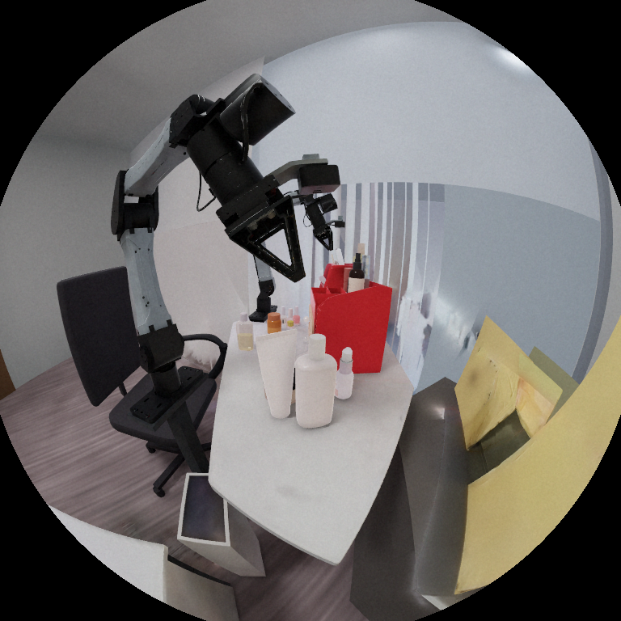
Depth estimate for pixel [219, 114], please. 16.0 cm.
Could you estimate how far the white bottle at [308, 402] is from the camera? 34.0 cm.
What's the depth of the yellow-orange paper at [530, 407] in this frame? 25.7 cm.
Find the depth of the tall whitish box at [213, 533]. 24.2 cm.
Which is nearer in depth, the white squeeze tube at [280, 370] or pixel [123, 267]? The white squeeze tube at [280, 370].
Find the depth of pixel [220, 543]. 22.2 cm.
